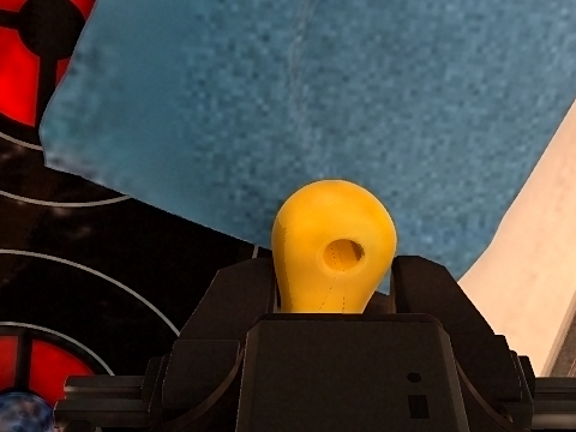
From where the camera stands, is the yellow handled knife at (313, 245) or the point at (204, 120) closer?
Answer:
yellow handled knife at (313, 245)
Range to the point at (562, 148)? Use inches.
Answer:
8.7
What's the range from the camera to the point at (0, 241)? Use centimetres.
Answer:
22.9
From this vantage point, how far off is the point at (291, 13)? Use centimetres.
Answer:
19.5
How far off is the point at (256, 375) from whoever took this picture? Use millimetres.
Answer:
111
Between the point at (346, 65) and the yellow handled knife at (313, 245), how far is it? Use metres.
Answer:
0.051
